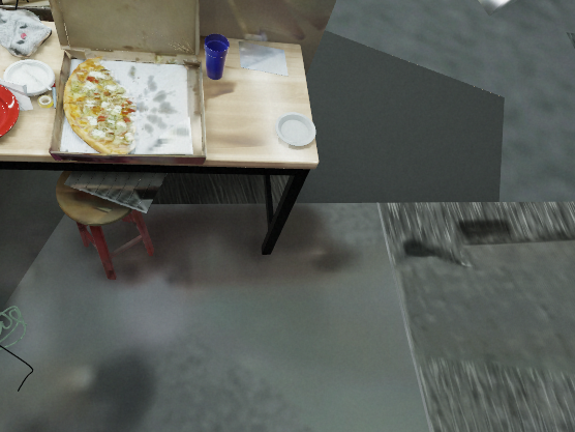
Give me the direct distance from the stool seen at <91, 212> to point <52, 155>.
Around 35 centimeters
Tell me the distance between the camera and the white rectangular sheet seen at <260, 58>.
Around 176 centimeters
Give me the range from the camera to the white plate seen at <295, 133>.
Around 163 centimeters
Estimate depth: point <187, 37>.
Around 162 centimeters
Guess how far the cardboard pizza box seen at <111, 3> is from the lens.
Around 148 centimeters
